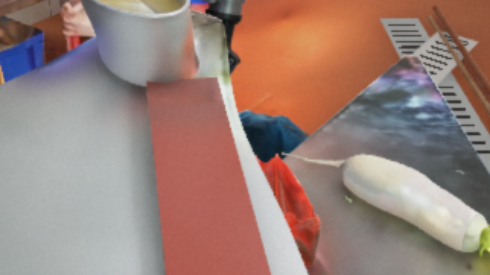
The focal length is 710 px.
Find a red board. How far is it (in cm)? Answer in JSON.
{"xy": [183, 132], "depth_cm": 51.8}
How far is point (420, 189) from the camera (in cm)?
97.8
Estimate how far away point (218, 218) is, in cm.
43.8
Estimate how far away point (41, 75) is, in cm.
61.0
